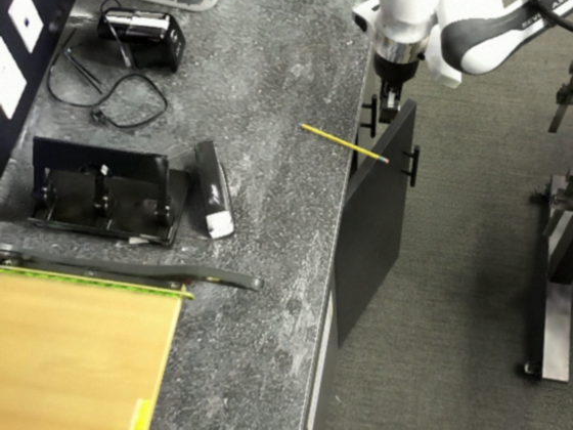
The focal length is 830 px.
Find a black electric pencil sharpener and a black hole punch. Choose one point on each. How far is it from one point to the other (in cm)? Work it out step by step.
Black electric pencil sharpener: at (165, 37), depth ≈ 154.3 cm
Black hole punch: at (127, 186), depth ≈ 147.9 cm
Gap across the image ≈ 28.4 cm
Depth gap = 154.3 - 147.9 = 6.4 cm
Distance = √(gap across the image² + depth gap²) = √(28.4² + 6.4²) = 29.1 cm
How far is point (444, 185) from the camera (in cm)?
246.8
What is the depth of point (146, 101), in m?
1.586
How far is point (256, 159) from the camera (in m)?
1.517
